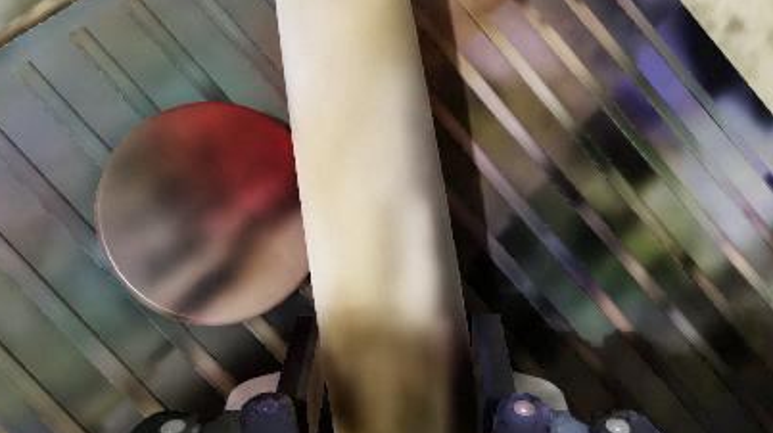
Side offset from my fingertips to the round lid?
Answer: Left 61 mm
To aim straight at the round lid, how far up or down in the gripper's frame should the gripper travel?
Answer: Up 42 mm
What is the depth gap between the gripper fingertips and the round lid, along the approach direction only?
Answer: About 22 mm
